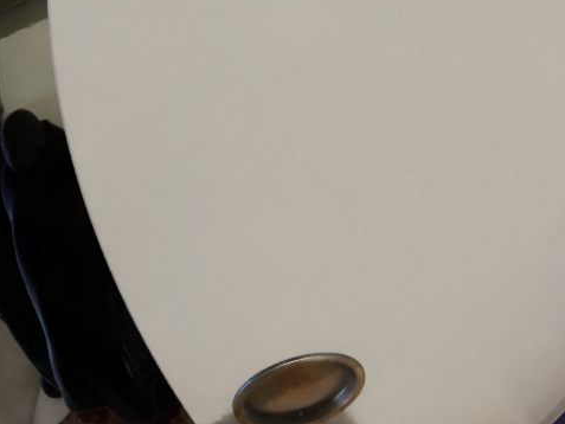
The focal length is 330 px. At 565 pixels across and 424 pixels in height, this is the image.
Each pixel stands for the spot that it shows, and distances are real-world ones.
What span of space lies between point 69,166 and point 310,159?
0.544m

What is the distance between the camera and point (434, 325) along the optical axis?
0.420ft

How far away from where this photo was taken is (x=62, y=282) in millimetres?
413

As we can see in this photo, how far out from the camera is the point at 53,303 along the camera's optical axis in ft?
1.286

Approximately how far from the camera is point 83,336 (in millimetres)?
395

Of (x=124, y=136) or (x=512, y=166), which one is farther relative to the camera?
(x=512, y=166)

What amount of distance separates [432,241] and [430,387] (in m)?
0.116

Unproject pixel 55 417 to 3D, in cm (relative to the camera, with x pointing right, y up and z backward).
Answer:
(-57.1, -45.8, -53.9)

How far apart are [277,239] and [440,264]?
6.5 cm

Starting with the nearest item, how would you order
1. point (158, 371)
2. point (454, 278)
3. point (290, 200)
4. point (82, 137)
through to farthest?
1. point (82, 137)
2. point (290, 200)
3. point (454, 278)
4. point (158, 371)

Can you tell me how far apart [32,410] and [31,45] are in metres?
0.813

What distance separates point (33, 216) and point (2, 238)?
8.2cm

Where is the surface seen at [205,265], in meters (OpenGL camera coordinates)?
(-0.021, -0.014, -0.087)

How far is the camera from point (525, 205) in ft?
0.359

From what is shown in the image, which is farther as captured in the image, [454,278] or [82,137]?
[454,278]

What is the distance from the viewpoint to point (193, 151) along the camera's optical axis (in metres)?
0.073

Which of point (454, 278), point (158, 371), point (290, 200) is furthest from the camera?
point (158, 371)

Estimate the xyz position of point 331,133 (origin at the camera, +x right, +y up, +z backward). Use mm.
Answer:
(12, 20, -79)

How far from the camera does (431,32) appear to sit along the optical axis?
72 millimetres

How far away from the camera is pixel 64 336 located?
0.389 metres

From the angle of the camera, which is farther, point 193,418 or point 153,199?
point 193,418

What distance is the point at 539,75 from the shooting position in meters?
0.083

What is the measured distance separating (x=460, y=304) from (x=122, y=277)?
0.442 feet
